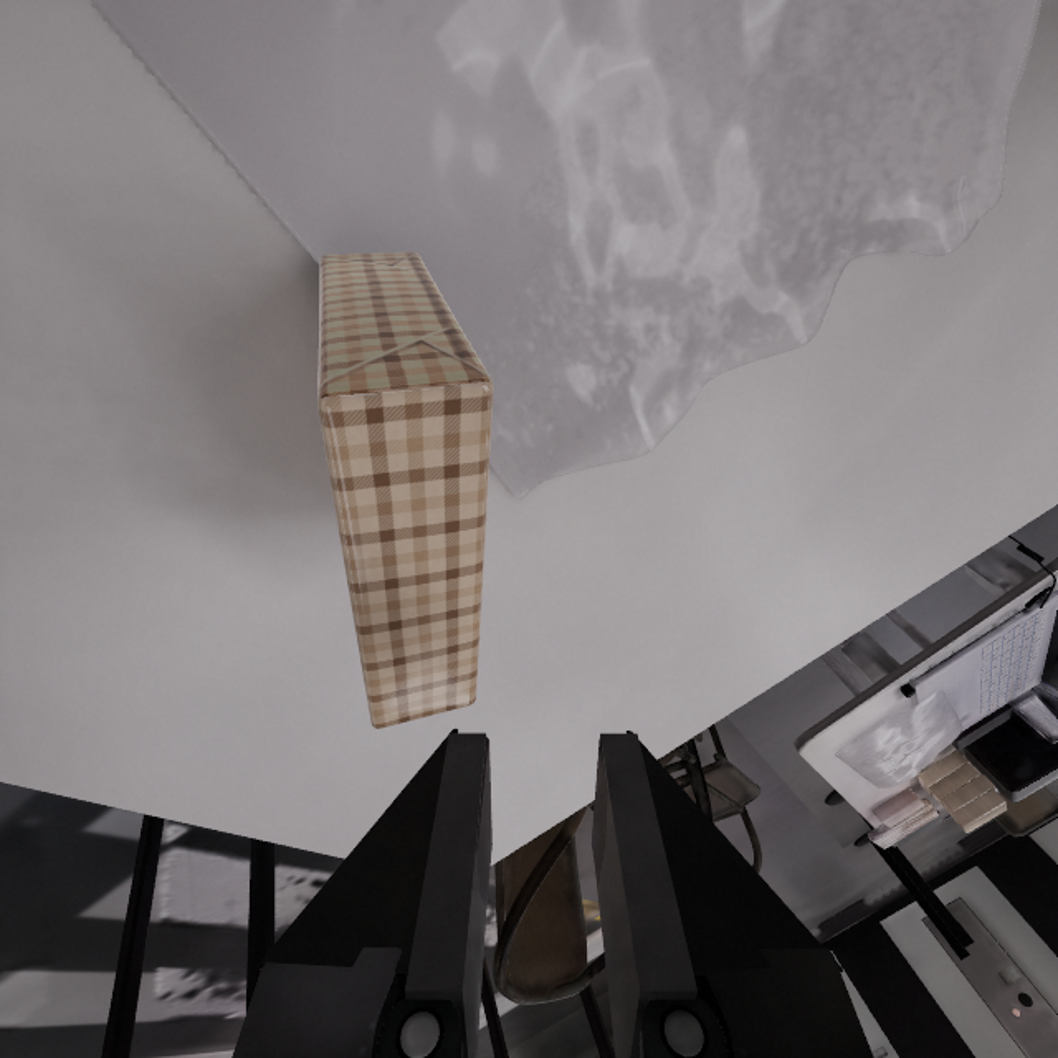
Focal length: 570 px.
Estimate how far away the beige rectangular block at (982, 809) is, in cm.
114.0
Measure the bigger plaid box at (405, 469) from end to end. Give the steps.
Actual span ≈ 13.3 cm
Edge pixels: (405, 251), (405, 722)
Span in the image = 722 - 251 = 471 px
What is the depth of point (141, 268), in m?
0.162
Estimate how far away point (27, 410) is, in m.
0.174
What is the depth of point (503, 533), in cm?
27.2
